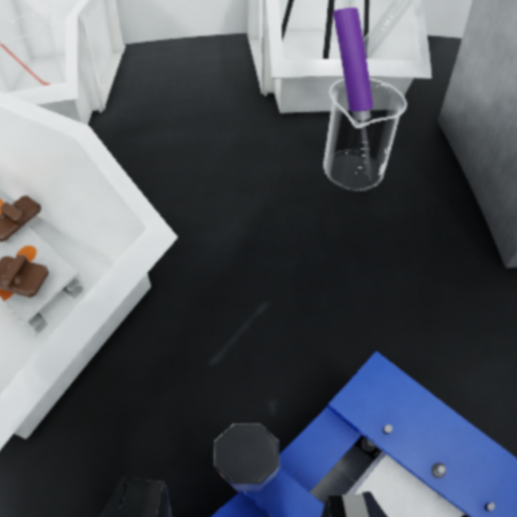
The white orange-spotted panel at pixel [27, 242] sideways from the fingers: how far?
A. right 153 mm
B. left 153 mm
B. left 153 mm
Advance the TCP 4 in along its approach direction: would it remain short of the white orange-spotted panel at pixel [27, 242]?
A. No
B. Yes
B. Yes
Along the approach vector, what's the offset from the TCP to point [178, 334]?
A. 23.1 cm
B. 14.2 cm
B. 14.2 cm
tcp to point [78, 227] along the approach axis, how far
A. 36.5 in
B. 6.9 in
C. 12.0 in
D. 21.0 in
B. 6.9 in
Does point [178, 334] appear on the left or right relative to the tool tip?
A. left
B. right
A. left
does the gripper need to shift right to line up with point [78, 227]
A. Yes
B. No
B. No
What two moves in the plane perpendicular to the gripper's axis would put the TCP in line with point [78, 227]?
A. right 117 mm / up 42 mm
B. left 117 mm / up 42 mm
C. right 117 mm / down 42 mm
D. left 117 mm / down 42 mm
B. left 117 mm / up 42 mm
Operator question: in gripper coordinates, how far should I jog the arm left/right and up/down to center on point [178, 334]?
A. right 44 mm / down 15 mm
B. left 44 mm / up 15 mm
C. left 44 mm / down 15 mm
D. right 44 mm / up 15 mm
C. left 44 mm / down 15 mm
